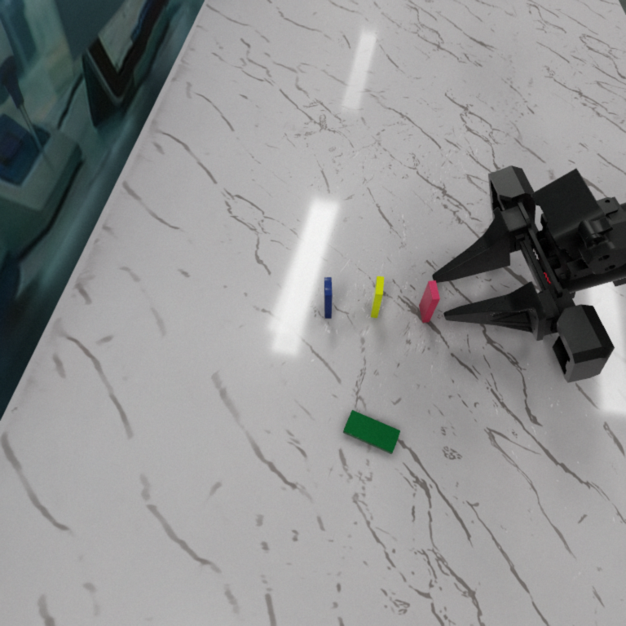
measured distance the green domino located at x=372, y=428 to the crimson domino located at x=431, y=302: 121 millimeters
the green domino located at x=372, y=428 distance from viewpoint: 343 millimeters
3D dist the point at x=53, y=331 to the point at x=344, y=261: 299 millimeters
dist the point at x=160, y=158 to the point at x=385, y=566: 505 millimeters
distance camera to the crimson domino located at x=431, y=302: 364 millimeters
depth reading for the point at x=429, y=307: 372 millimeters
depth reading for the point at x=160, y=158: 522 millimeters
